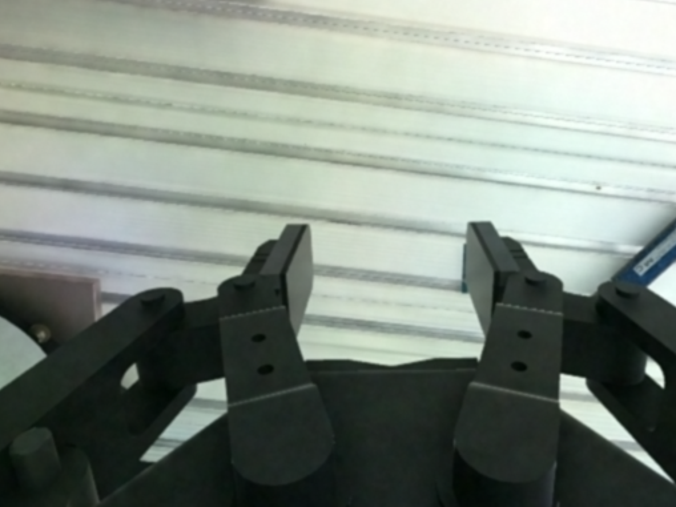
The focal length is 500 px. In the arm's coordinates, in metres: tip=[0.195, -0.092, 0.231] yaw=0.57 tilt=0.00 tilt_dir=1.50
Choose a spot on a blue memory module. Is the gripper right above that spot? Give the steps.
Blue memory module: at (650, 262)
Spot straight below the gripper: (385, 144)
Gap right in the picture: about 0.167 m
Gap up in the picture: about -0.075 m
Picture right, in the arm's axes = (cos(yaw), sin(yaw)) = (cos(0.57), sin(0.57)) = (0.842, 0.540)
Picture up, in the arm's axes = (-sin(yaw), cos(yaw)) = (-0.540, 0.842)
Move = gap right * picture right + gap up * picture up = 0.167 * (0.842, 0.540) + (-0.075) * (-0.540, 0.842) = (0.181, 0.027) m
Goal = tip + move = (0.195, -0.092) + (0.181, 0.027) = (0.376, -0.065) m
Length of the move = sqrt(0.181^2 + 0.027^2) = 0.183 m
Lined up (within 0.02 m)? 0.183 >= 0.02, so no
